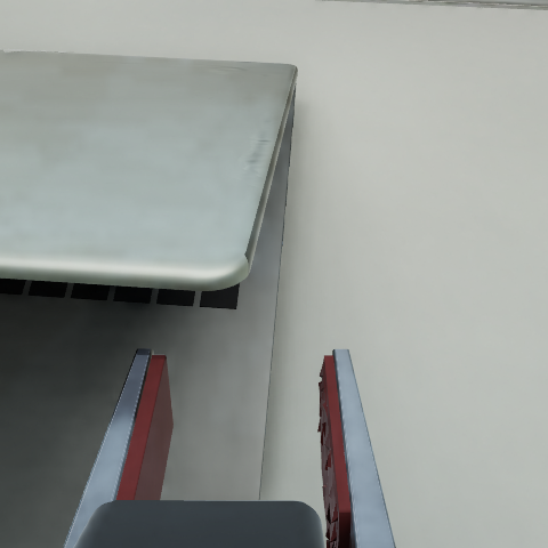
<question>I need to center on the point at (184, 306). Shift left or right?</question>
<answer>left</answer>
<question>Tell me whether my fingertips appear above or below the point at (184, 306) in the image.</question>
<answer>below</answer>
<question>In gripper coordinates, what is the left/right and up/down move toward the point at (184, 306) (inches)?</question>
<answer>left by 1.2 / down by 2.4</answer>
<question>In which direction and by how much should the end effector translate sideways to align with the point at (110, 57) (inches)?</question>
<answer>left by 3.0</answer>
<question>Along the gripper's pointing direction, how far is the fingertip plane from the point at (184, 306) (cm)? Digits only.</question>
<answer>12.3</answer>
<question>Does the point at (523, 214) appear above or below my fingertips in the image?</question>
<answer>above</answer>
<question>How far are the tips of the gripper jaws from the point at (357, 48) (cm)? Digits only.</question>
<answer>28.5</answer>
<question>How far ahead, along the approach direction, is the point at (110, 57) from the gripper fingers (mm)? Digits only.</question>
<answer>229</answer>
